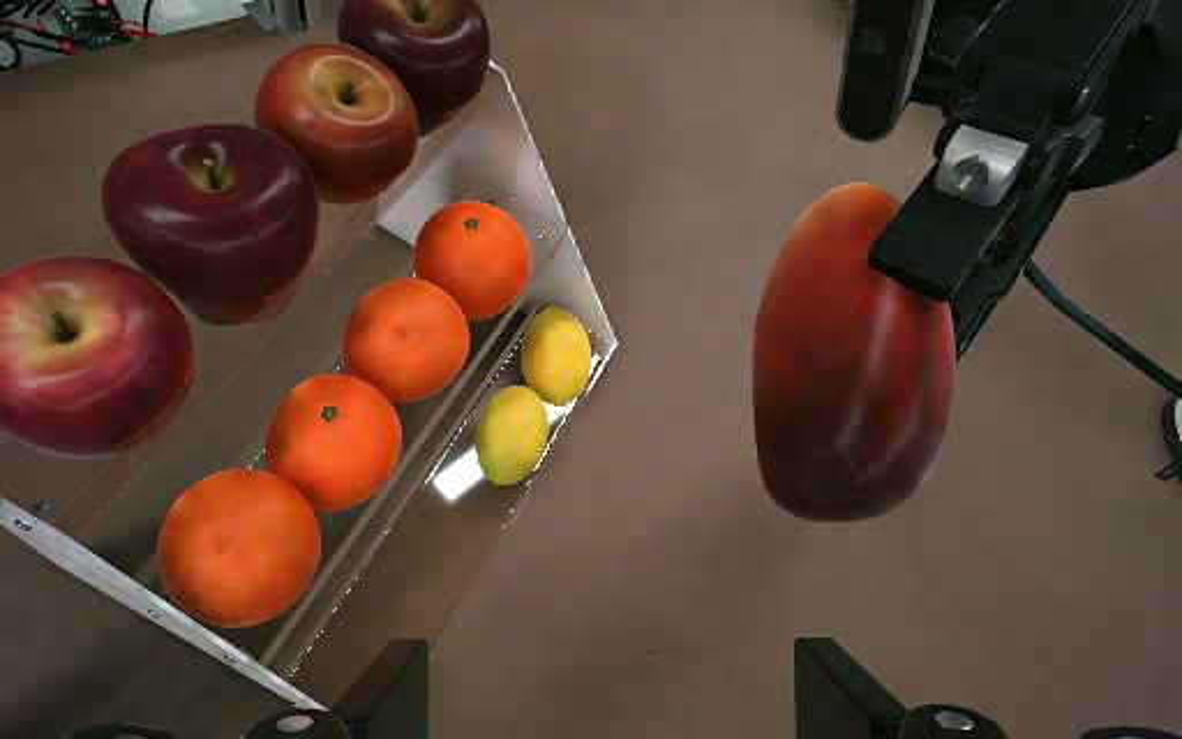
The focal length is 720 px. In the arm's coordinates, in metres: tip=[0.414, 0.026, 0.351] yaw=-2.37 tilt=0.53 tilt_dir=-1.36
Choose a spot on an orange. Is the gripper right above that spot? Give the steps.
Orange: at (421, 322)
Spot straight below the gripper: (416, 728)
Offset right in the image ≈ -0.037 m
Offset up in the image ≈ 0.204 m
Image right, in the arm's axes = (cos(yaw), sin(yaw)) = (cos(-2.37), sin(-2.37)) = (-0.717, -0.697)
Image up, in the arm's axes = (-sin(yaw), cos(yaw)) = (0.697, -0.717)
Move = offset right · image right + offset up · image up = -0.037 · (-0.717, -0.697) + 0.204 · (0.697, -0.717) = (0.169, -0.120) m
Goal = tip + move = (0.414, 0.026) + (0.169, -0.120) = (0.583, -0.094) m
Distance to move = √(0.169² + (-0.120)²) = 0.207 m
Lined up (within 0.02 m)? 0.207 ≥ 0.02, so no
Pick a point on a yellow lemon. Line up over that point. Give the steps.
Yellow lemon: at (525, 442)
Spot straight below the gripper: (416, 728)
Offset right in the image ≈ 0.051 m
Offset up in the image ≈ 0.186 m
Image right, in the arm's axes = (cos(yaw), sin(yaw)) = (cos(-2.37), sin(-2.37)) = (-0.717, -0.697)
Image up, in the arm's axes = (-sin(yaw), cos(yaw)) = (0.697, -0.717)
Move = offset right · image right + offset up · image up = 0.051 · (-0.717, -0.697) + 0.186 · (0.697, -0.717) = (0.093, -0.169) m
Goal = tip + move = (0.414, 0.026) + (0.093, -0.169) = (0.507, -0.143) m
Distance to move = √(0.093² + (-0.169)²) = 0.193 m
Lined up before moving (within 0.02 m)? 0.193 ≥ 0.02, so no
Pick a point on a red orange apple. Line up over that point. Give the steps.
Red orange apple: at (333, 135)
Spot straight below the gripper: (416, 728)
Offset right in the image ≈ -0.092 m
Offset up in the image ≈ 0.247 m
Image right, in the arm's axes = (cos(yaw), sin(yaw)) = (cos(-2.37), sin(-2.37)) = (-0.717, -0.697)
Image up, in the arm's axes = (-sin(yaw), cos(yaw)) = (0.697, -0.717)
Move = offset right · image right + offset up · image up = -0.092 · (-0.717, -0.697) + 0.247 · (0.697, -0.717) = (0.238, -0.113) m
Goal = tip + move = (0.414, 0.026) + (0.238, -0.113) = (0.652, -0.087) m
Distance to move = √(0.238² + (-0.113)²) = 0.263 m
Lined up before moving (within 0.02 m)? 0.263 ≥ 0.02, so no
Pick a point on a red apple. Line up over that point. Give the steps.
Red apple: at (63, 317)
Spot straight below the gripper: (416, 728)
Offset right in the image ≈ -0.169 m
Offset up in the image ≈ 0.129 m
Image right, in the arm's axes = (cos(yaw), sin(yaw)) = (cos(-2.37), sin(-2.37)) = (-0.717, -0.697)
Image up, in the arm's axes = (-sin(yaw), cos(yaw)) = (0.697, -0.717)
Move = offset right · image right + offset up · image up = -0.169 · (-0.717, -0.697) + 0.129 · (0.697, -0.717) = (0.211, 0.025) m
Goal = tip + move = (0.414, 0.026) + (0.211, 0.025) = (0.625, 0.051) m
Distance to move = √(0.211² + 0.025²) = 0.212 m
Lined up before moving (within 0.02 m)? 0.212 ≥ 0.02, so no
